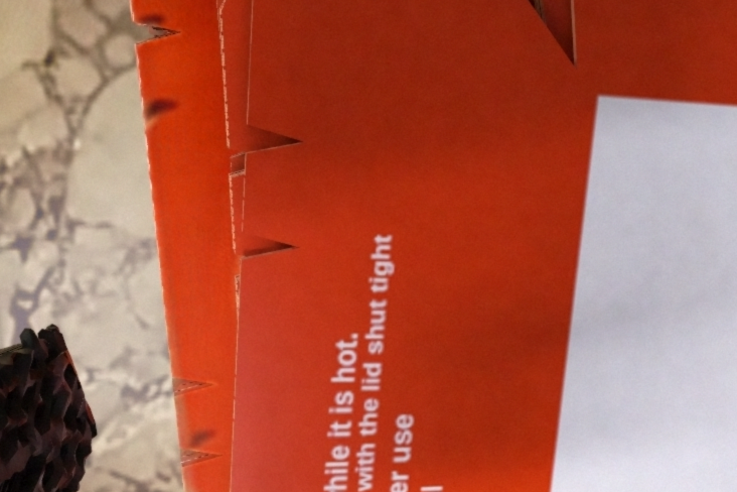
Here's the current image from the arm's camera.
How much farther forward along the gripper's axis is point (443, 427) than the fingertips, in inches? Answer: about 2.9 in
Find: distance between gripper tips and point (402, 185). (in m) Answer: about 0.085 m
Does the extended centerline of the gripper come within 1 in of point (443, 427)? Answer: no
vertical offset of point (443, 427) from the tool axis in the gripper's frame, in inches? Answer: down 2.4 in
